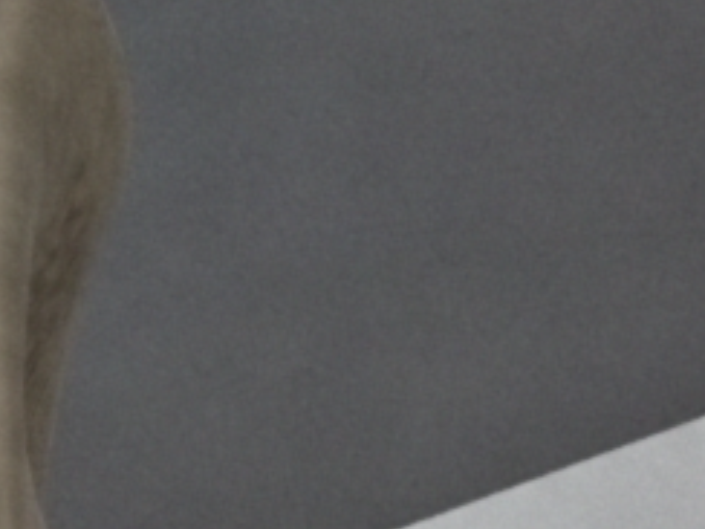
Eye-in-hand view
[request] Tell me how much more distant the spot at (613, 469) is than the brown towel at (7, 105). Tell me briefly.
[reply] The spot at (613, 469) is farther by 0.42 meters.
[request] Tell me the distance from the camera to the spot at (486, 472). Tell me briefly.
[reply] It's roughly 1.51 meters from the lens.
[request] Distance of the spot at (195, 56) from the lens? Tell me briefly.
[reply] Roughly 1.83 meters.
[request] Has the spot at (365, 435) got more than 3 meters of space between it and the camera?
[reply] Nope
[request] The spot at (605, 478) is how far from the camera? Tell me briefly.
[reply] Estimated at 0.56 meters.
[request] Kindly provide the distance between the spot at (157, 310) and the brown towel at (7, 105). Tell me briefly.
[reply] 1.53 meters
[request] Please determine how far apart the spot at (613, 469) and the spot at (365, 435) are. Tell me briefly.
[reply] Straight line: 1.00 meters.
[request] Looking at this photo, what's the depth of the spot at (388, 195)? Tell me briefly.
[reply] Roughly 1.69 meters.
